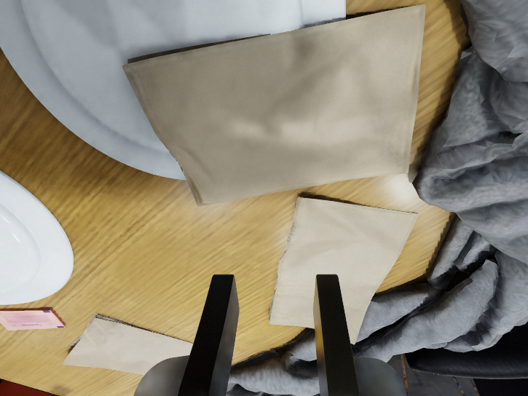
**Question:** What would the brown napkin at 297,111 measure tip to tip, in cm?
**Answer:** 16.2cm

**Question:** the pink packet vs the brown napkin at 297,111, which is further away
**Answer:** the pink packet

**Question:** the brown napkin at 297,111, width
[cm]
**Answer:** 10.4cm

